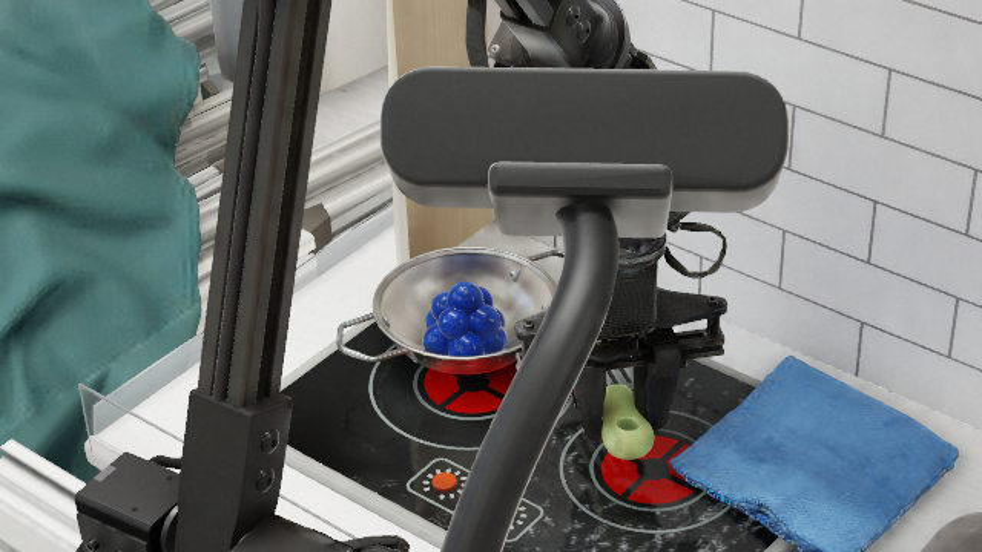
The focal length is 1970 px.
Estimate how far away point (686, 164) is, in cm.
44.8
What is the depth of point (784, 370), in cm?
101.4
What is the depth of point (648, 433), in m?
0.927
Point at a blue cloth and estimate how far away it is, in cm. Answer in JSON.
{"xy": [826, 492], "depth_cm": 93.6}
